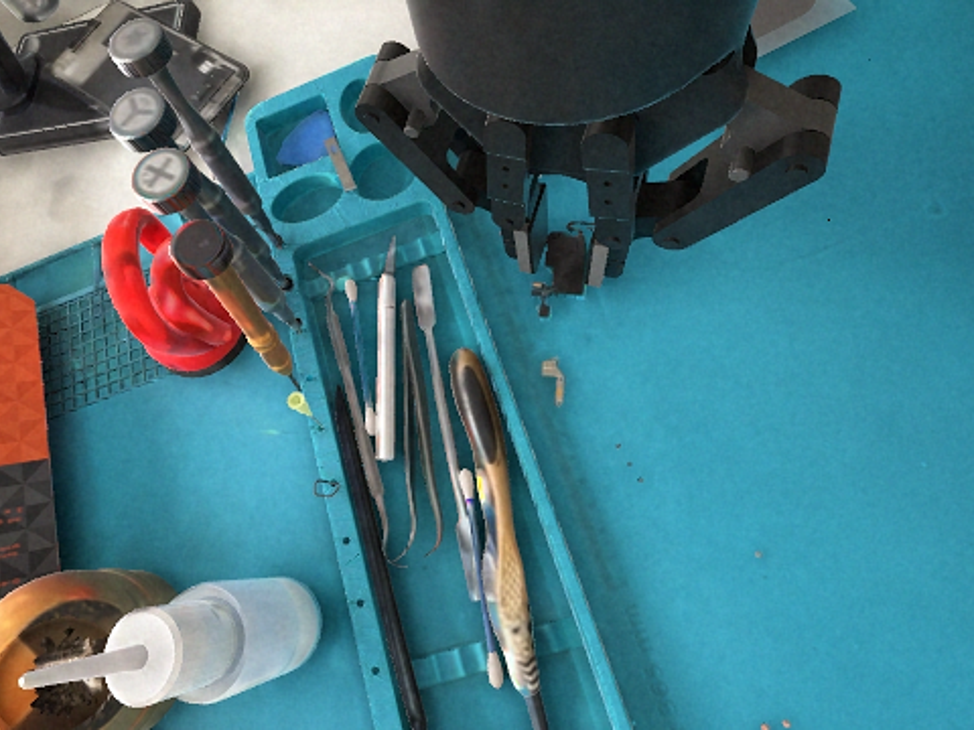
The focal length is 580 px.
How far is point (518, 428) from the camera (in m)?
0.234
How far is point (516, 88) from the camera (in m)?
0.114
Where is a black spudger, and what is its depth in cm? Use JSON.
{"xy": [374, 540], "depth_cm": 23.8}
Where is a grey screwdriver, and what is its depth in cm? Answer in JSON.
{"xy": [136, 45], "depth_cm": 17.8}
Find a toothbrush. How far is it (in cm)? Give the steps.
Location: (494, 485)
Edge pixels: (468, 348), (523, 697)
Apparent size = √((523 - 468)² + (697 - 348)²) = 353 px
Real size ≈ 13.3 cm
Distance = focal length · real size / apparent size = 580 · 13.3 / 353 = 21.9 cm
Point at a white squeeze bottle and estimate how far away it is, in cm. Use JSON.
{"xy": [283, 621], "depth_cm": 20.6}
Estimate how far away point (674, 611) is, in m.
0.211
